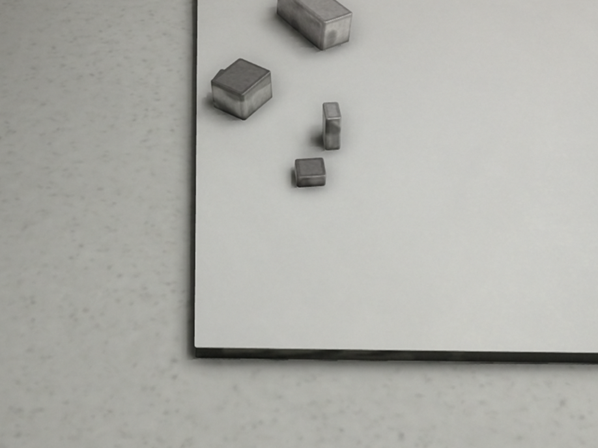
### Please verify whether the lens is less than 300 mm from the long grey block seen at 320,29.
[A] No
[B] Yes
[A] No

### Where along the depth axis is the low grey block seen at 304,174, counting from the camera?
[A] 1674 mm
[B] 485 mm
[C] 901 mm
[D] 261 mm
[B] 485 mm

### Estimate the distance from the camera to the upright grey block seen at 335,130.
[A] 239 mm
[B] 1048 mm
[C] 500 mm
[C] 500 mm

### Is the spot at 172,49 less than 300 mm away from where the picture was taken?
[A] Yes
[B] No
[B] No

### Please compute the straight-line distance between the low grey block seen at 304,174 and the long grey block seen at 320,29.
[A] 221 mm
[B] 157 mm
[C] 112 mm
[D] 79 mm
[C] 112 mm

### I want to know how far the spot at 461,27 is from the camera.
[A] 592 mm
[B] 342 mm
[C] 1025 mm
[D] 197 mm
[A] 592 mm

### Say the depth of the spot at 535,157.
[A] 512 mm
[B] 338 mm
[A] 512 mm

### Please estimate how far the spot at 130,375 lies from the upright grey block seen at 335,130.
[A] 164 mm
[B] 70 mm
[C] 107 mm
[A] 164 mm

